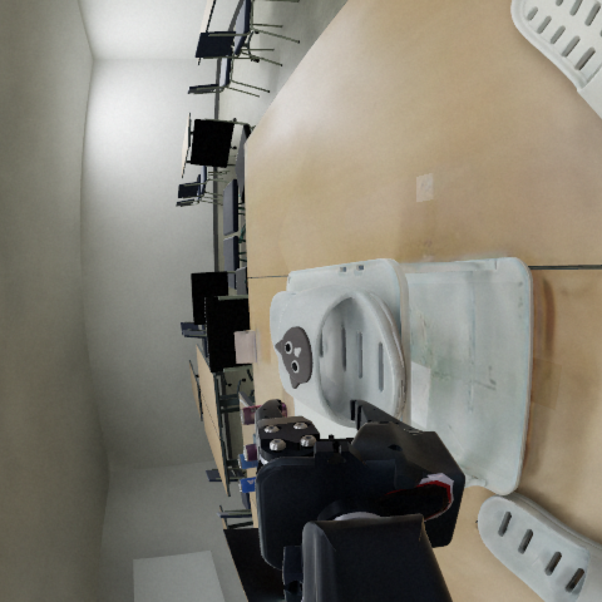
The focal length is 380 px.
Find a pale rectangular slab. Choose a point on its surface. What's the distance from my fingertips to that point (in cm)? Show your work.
Where the fingertips would meet: at (320, 403), depth ≈ 20.1 cm
Pale rectangular slab: at (242, 346), depth ≈ 138.5 cm
Ahead = object depth - fingertip depth = 138.5 - 20.1 = 118.4 cm
Right of the fingertips ≈ -25.4 cm
Down from the fingertips ≈ 11.4 cm
Total distance = √(ahead² + right² + down²) = √(118.4² + (-25.4)² + 11.4²) = 121.6 cm
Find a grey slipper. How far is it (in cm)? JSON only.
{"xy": [346, 350], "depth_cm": 29.9}
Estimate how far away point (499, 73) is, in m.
0.314
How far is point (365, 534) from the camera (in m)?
0.065
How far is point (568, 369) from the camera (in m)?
0.282
